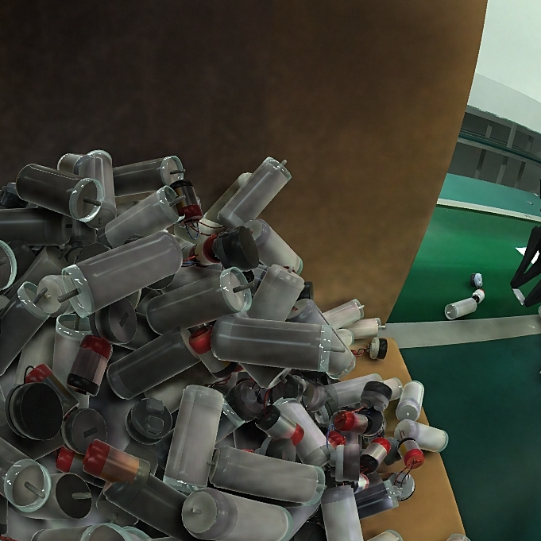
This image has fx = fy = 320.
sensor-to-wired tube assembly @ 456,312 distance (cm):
35.7
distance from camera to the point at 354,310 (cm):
29.8
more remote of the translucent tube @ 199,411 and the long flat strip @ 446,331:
long flat strip
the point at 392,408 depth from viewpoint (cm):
25.6
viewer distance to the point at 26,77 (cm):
14.9
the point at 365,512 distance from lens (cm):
14.9
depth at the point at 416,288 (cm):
42.3
